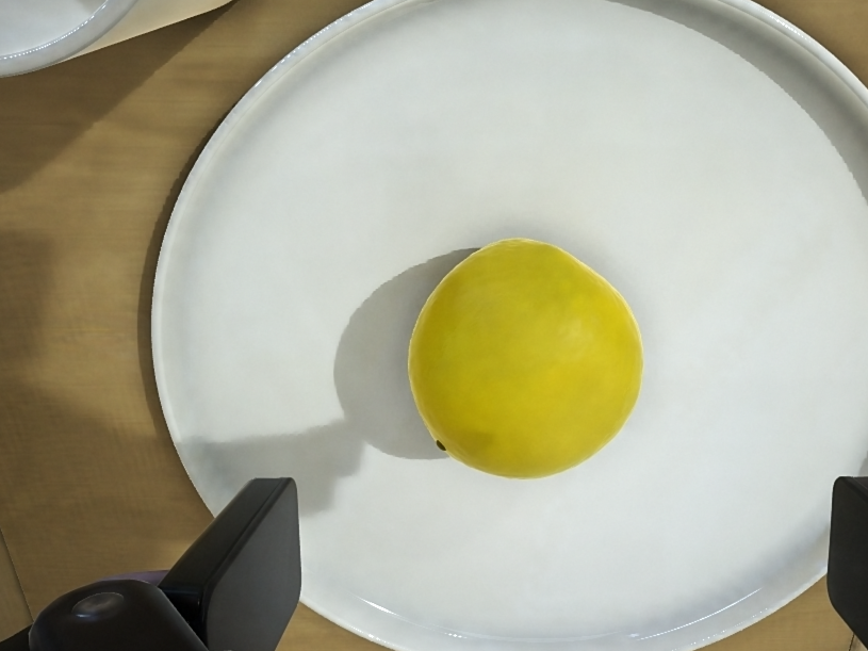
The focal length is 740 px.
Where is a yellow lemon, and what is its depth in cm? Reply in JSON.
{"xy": [534, 328], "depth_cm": 19.5}
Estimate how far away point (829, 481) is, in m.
0.286
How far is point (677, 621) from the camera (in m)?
0.311
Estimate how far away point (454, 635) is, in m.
0.313
